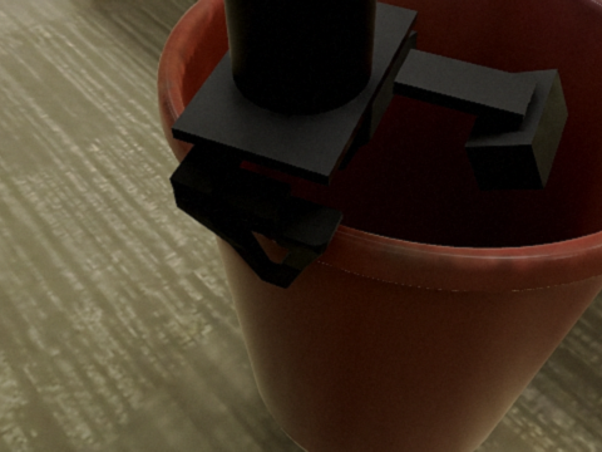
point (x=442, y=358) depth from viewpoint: 0.407 m
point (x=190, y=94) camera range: 0.449 m
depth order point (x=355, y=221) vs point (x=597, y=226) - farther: Point (x=355, y=221)
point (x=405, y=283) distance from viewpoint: 0.333 m
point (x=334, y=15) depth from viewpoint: 0.261 m
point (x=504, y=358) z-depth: 0.421 m
